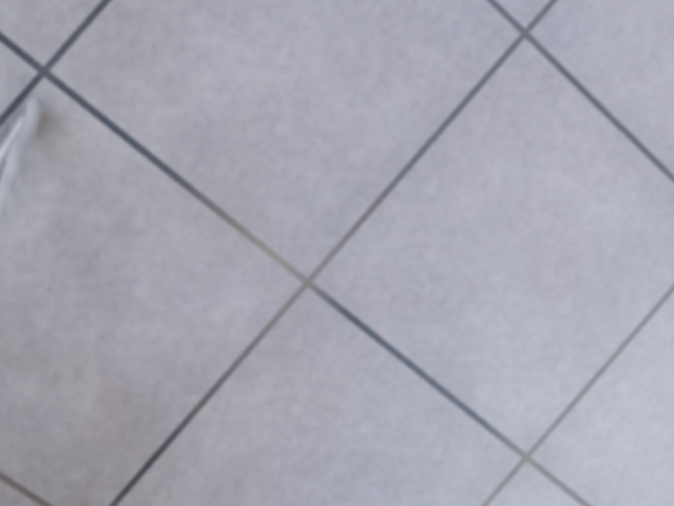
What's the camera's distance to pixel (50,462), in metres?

1.154 m

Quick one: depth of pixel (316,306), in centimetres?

116.9 cm

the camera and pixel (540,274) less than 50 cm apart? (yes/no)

no

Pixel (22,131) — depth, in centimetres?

98.2 cm

